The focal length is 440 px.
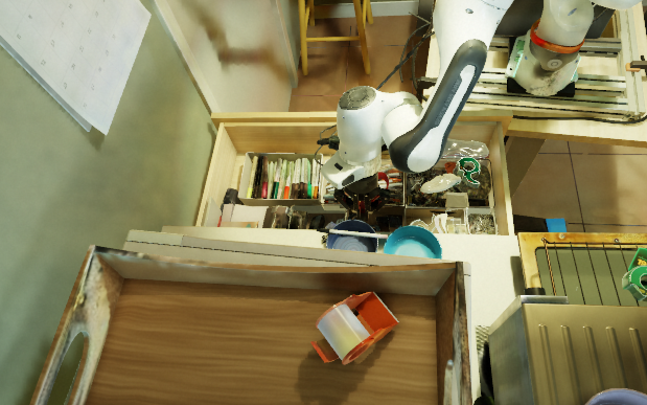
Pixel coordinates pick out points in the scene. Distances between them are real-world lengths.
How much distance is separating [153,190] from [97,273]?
411mm

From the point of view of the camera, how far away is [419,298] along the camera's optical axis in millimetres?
582

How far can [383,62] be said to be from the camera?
2444mm

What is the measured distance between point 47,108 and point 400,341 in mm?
625

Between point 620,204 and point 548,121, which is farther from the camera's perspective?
point 620,204

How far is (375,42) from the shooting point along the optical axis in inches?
99.23

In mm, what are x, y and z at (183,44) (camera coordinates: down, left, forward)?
(-388, 345, 1089)

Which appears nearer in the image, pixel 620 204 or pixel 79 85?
pixel 79 85

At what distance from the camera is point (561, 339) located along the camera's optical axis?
59.0cm

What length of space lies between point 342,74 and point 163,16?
154.3 centimetres

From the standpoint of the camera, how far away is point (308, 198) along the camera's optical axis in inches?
47.70

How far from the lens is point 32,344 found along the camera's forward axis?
66.4 cm

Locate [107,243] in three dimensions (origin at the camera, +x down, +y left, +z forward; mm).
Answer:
(77, 409, 834)

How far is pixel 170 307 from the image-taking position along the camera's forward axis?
2.029ft

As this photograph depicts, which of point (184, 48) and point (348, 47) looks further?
point (348, 47)

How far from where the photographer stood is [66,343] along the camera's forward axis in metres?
0.556

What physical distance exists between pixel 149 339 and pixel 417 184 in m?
0.807
